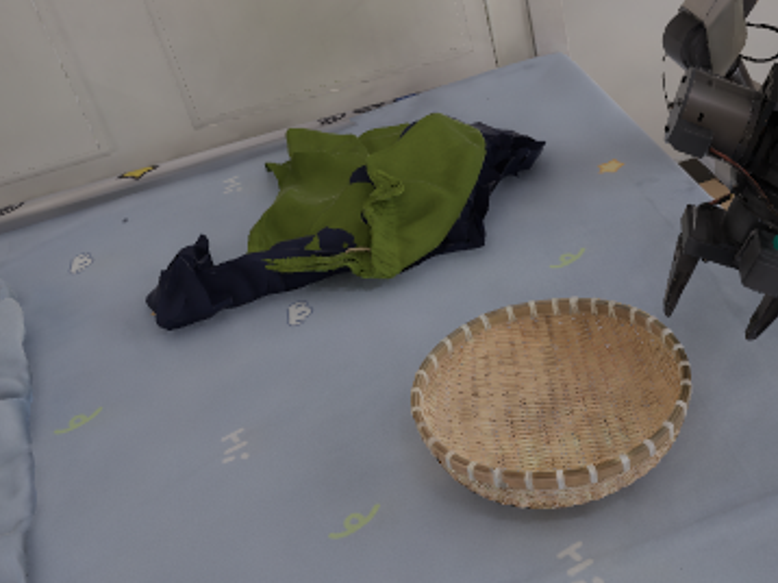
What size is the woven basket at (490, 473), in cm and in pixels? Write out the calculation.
Real size ≈ 27.3 cm
Edge pixels: (411, 403), (688, 403)
Size in the image = 688 − 411 = 277 px
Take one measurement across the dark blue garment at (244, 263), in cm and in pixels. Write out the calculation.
Real size ≈ 28.2 cm
Edge pixels: (145, 296), (344, 230)
Size in the image = √((344 − 145)² + (296 − 230)²) = 210 px
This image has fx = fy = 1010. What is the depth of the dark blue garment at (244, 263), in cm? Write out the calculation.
Depth = focal length × real size ÷ size in the image = 1010 × 28.2 ÷ 210 = 135.6 cm
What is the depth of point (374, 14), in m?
1.71
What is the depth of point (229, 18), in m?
1.63
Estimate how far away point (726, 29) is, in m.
1.31
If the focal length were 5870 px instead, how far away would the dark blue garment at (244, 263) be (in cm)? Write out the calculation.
Depth = focal length × real size ÷ size in the image = 5870 × 28.2 ÷ 210 = 788.3 cm
